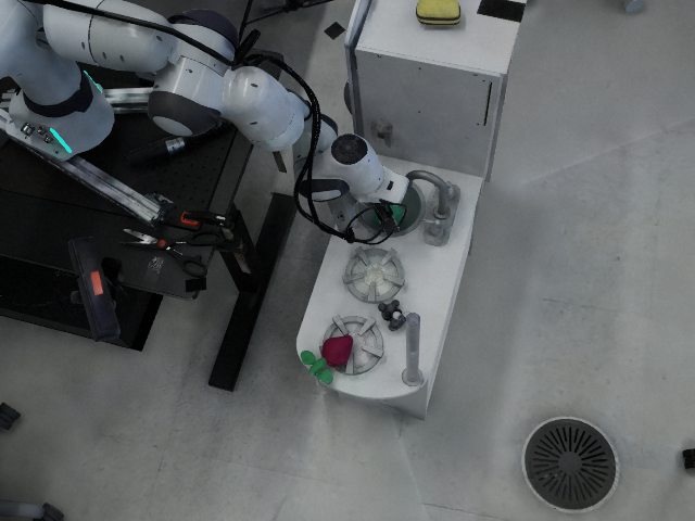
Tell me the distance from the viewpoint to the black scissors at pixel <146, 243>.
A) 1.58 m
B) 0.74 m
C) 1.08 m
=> A
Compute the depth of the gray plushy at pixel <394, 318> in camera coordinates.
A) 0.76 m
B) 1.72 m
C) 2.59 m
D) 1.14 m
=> B
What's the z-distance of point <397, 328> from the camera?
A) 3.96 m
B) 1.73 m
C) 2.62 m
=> B
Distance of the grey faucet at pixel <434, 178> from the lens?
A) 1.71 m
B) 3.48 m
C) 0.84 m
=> A
